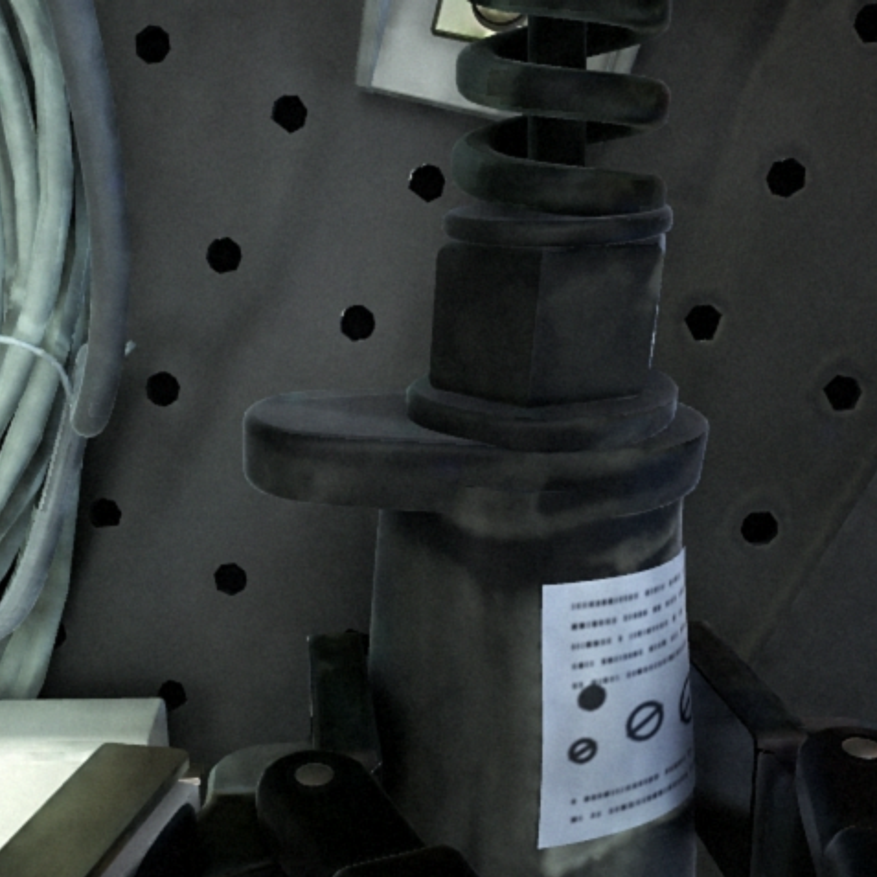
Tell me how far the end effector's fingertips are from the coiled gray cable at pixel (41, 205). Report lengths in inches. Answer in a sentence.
The coiled gray cable at pixel (41, 205) is 4.0 inches away.
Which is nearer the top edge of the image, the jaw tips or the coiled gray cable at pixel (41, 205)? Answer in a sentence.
The coiled gray cable at pixel (41, 205) is nearer the top of the image than the jaw tips.
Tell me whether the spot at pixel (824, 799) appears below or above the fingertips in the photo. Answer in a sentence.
The spot at pixel (824, 799) appears below the fingertips in the photo.
